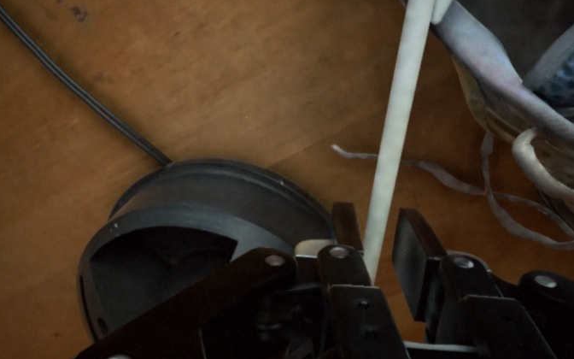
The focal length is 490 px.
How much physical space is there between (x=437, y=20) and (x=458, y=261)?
0.215ft

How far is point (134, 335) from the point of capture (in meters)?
0.089

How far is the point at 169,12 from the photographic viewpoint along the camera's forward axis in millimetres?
254

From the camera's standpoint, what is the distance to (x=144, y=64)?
0.888ft

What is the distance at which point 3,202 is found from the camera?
342mm

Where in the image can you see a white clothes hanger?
(421, 8)

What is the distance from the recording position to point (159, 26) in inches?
10.19

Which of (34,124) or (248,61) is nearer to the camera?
(248,61)

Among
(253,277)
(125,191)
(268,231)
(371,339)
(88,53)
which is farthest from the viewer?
(125,191)

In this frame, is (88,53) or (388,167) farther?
(88,53)

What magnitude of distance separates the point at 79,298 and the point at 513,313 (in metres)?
0.248

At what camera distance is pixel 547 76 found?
0.132m

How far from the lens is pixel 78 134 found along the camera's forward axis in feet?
0.991

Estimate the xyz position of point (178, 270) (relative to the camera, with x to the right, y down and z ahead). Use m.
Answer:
(-0.063, 0.052, 0.283)

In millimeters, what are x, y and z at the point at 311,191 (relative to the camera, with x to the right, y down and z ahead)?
(14, 7, 285)

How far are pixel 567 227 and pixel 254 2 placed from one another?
6.88 inches

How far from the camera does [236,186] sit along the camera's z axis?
268 millimetres
